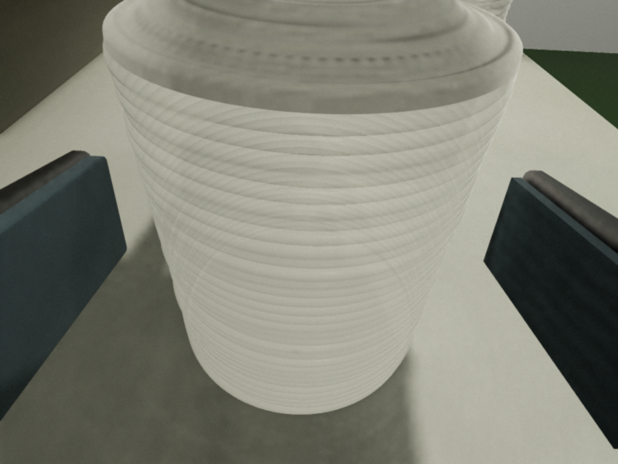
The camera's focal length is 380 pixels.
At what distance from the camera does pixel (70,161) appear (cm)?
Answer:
About 6.8 cm from the camera.
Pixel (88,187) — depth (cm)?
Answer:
Estimated at 6.7 cm.
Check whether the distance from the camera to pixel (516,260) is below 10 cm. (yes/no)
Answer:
yes
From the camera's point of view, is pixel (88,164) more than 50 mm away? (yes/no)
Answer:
yes
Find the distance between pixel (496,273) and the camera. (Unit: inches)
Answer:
Its depth is about 3.1 in.
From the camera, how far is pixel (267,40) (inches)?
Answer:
It's about 2.6 in away.
